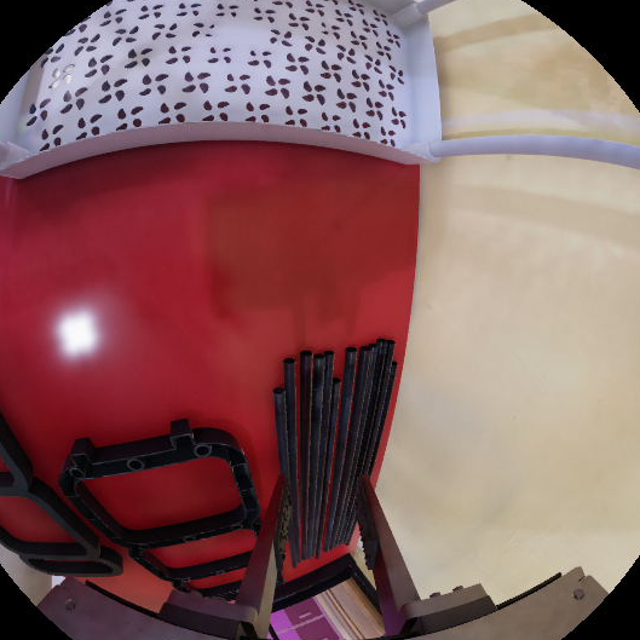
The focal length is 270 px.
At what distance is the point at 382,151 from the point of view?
0.628ft

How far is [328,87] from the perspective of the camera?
16.6cm

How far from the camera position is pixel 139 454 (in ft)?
0.563

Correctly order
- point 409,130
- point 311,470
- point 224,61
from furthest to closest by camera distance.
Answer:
point 311,470, point 409,130, point 224,61

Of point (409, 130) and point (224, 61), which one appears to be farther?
point (409, 130)

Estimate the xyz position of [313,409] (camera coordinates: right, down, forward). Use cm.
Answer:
(-0.6, 9.1, 26.3)

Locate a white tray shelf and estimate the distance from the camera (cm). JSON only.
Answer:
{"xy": [421, 139], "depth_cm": 21.2}

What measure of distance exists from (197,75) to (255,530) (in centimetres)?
48.2

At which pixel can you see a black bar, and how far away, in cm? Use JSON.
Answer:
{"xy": [381, 430], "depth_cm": 33.2}

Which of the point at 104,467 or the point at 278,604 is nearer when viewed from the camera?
the point at 104,467

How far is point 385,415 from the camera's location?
32.4 cm

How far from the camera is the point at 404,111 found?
0.671 feet

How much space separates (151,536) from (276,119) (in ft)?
1.481

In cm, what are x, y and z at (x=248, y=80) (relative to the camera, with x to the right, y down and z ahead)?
(-5.1, -17.7, 13.9)

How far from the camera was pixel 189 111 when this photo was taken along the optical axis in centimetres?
13.1

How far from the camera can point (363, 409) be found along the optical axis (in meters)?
0.301

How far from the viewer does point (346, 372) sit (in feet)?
0.874

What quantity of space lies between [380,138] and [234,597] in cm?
83.2

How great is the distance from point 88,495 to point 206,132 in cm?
34.4
